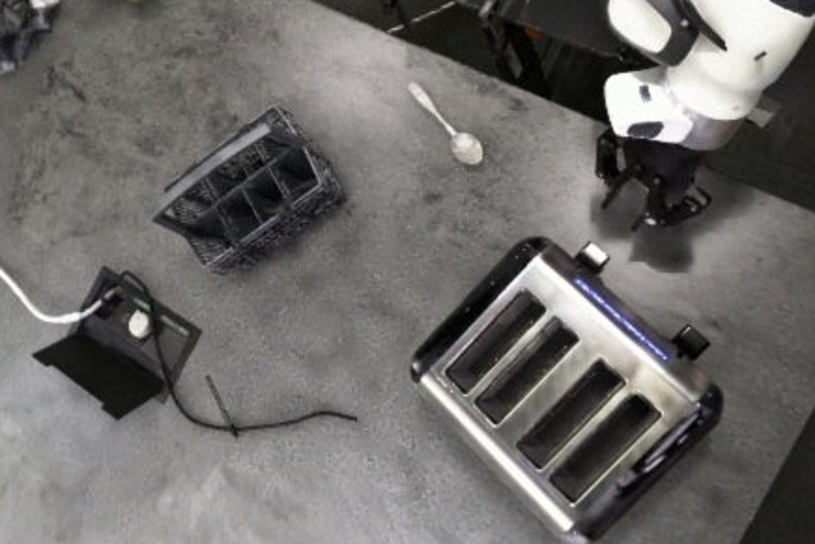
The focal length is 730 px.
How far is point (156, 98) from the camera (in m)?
1.272
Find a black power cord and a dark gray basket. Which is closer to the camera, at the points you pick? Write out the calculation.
Black power cord: pixel (107, 305), depth ≈ 123.6 cm
Dark gray basket: pixel (270, 187), depth ≈ 110.4 cm
Comparison: 110.4 < 123.6
Answer: dark gray basket
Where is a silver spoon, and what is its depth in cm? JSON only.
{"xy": [466, 152], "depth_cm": 106.9}
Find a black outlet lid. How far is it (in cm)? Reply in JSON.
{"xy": [111, 384], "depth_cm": 116.1}
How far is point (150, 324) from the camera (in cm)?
122.1
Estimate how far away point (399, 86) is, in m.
1.125
